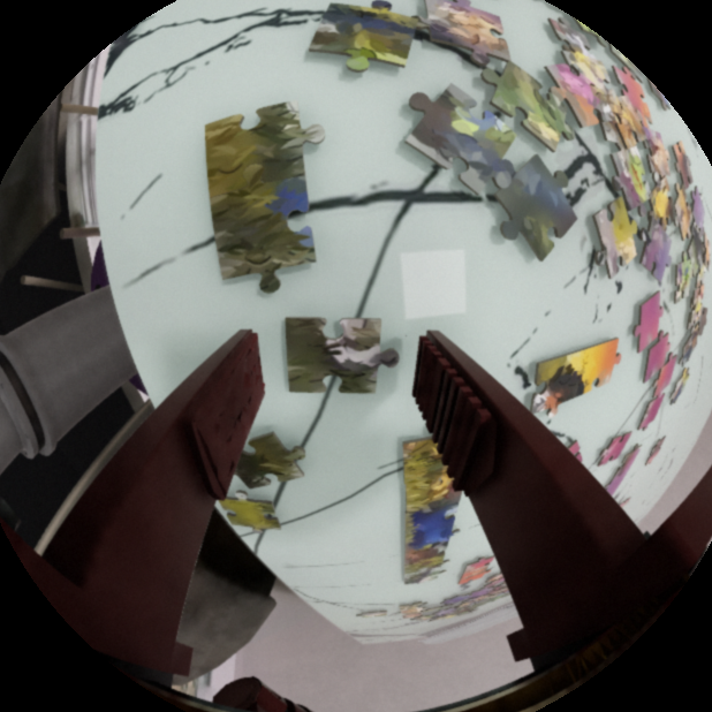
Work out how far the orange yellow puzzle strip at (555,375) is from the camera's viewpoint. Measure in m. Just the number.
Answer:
0.103
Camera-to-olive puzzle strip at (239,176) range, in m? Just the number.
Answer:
0.066
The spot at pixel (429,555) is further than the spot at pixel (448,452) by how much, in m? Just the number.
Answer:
0.106
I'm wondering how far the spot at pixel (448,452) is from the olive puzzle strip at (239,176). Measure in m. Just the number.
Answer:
0.095
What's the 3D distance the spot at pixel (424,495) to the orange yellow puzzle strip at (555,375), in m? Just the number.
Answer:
0.089
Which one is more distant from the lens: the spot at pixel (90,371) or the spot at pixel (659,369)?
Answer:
spot at pixel (90,371)
